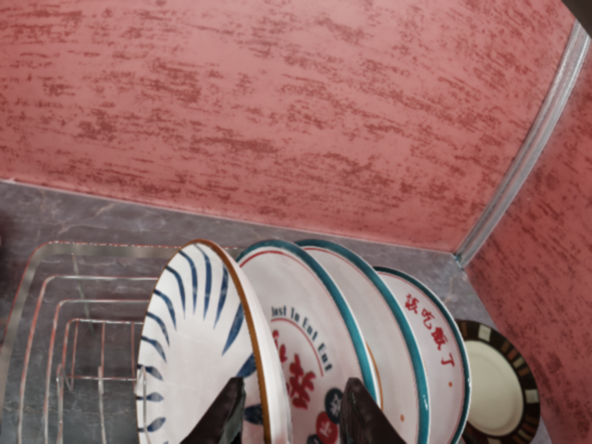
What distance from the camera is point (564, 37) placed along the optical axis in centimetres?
34.1

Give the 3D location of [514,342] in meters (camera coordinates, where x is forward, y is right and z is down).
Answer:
(0.464, 0.441, 0.244)

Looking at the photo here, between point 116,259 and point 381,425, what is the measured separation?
0.373m

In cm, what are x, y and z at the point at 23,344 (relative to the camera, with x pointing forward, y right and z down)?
(20.2, -28.0, 12.6)

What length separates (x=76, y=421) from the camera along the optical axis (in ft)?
0.578

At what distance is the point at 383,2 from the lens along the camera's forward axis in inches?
12.25

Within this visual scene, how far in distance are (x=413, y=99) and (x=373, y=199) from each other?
0.187 m

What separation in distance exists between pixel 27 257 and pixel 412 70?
1.924 ft

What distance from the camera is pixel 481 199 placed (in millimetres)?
560

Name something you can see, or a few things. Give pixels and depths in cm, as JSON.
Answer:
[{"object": "wire dish rack", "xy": [129, 249], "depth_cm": 22.4}]

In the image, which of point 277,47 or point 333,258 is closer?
point 333,258

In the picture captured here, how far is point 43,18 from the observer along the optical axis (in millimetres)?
245

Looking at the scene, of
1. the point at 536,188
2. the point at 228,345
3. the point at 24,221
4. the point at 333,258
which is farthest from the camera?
the point at 536,188

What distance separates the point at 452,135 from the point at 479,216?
0.790ft

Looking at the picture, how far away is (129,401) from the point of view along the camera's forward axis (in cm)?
21.4

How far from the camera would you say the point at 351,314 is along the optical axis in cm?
11.0

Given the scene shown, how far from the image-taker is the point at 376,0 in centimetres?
30.9

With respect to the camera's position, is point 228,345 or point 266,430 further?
point 228,345
